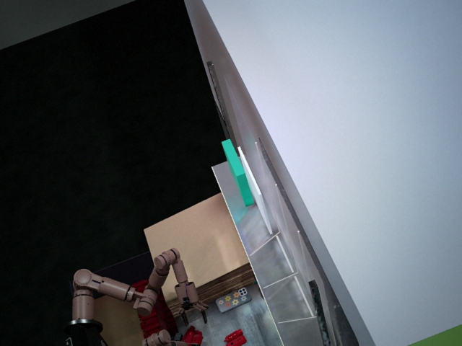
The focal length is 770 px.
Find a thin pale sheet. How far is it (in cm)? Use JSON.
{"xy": [257, 192], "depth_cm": 312.6}
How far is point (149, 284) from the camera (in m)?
3.362
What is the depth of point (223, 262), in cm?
354.8
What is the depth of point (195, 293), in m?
3.273
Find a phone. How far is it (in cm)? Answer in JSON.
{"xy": [225, 300], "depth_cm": 359.7}
